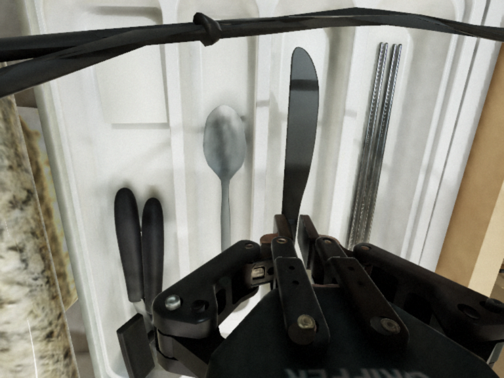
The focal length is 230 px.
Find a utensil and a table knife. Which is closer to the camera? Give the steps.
Utensil: pixel (377, 142), depth: about 20.6 cm
Table knife: pixel (304, 119), depth: about 14.7 cm
Comparison: 14.7 < 20.6
Closer to the camera: table knife
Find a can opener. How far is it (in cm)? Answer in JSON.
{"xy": [143, 252], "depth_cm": 22.4}
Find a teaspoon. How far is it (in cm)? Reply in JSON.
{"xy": [228, 122], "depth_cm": 20.1}
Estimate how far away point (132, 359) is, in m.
0.225
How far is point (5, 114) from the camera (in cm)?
12.4
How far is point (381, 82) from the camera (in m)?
0.193
